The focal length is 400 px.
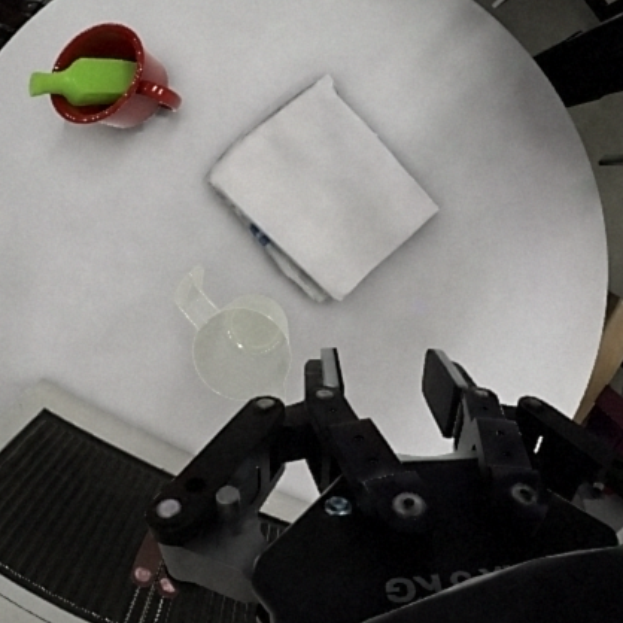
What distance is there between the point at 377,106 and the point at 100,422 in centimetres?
44.8

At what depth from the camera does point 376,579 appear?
0.191 feet

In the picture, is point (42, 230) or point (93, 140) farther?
point (42, 230)

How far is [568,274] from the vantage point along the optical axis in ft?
1.24

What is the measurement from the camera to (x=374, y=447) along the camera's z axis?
0.09m

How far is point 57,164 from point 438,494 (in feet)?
1.48

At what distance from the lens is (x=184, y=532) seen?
68mm

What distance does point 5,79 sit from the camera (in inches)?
12.44

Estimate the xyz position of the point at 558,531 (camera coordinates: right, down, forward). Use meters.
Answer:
(0.055, 0.046, 0.066)

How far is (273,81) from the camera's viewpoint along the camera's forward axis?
0.33 m

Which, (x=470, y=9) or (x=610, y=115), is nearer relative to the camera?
(x=470, y=9)

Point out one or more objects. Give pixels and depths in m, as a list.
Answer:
- chair (21, 21): 0.535 m
- clear measuring cup (242, 364): 0.382 m
- green toy (99, 79): 0.267 m
- white folded cloth (339, 212): 0.348 m

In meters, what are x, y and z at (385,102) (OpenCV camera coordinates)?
(0.068, -0.199, 0.337)

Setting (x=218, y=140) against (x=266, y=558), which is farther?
(x=218, y=140)

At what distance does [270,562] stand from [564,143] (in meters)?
0.45

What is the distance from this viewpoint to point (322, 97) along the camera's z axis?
0.32m

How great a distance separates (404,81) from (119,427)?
48.0cm

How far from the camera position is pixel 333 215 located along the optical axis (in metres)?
0.35
